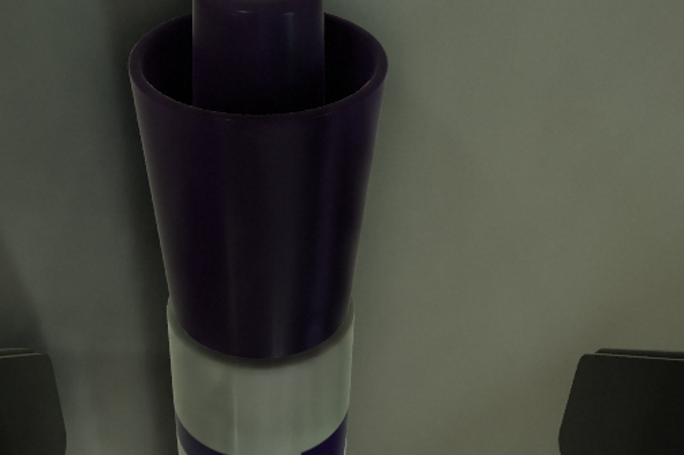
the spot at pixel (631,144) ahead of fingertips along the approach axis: 3.9 cm
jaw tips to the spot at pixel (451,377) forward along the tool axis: 2.7 cm
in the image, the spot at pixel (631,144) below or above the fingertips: Above
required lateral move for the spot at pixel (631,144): Right
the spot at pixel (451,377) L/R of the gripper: Right
